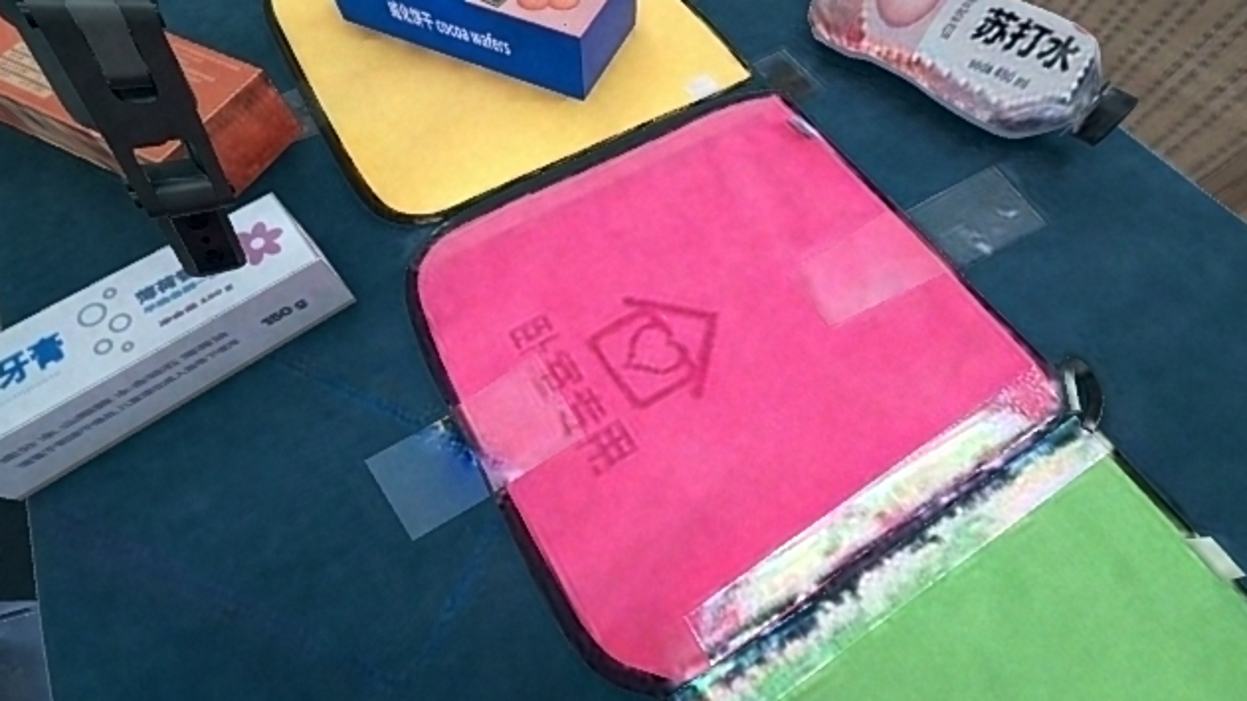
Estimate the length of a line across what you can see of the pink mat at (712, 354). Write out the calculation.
Physical size ≈ 29.9 cm
Endpoints: (587, 154), (850, 575)
Size in the image = sqrt((850 - 587)^2 + (575 - 154)^2) = 496 px
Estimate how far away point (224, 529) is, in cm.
24.4
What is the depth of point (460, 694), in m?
0.218
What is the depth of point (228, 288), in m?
0.248
